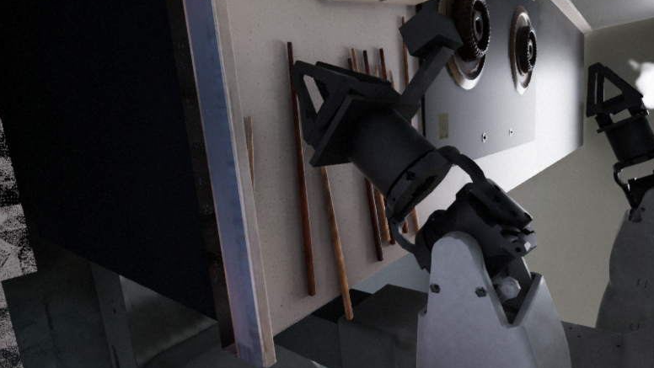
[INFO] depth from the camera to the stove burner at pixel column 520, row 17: 92.0 cm.
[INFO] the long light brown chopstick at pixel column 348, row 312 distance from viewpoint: 43.8 cm.
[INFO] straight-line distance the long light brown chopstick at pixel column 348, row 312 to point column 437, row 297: 22.3 cm.
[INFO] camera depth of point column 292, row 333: 74.8 cm.
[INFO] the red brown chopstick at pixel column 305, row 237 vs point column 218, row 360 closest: The red brown chopstick at pixel column 305, row 237.
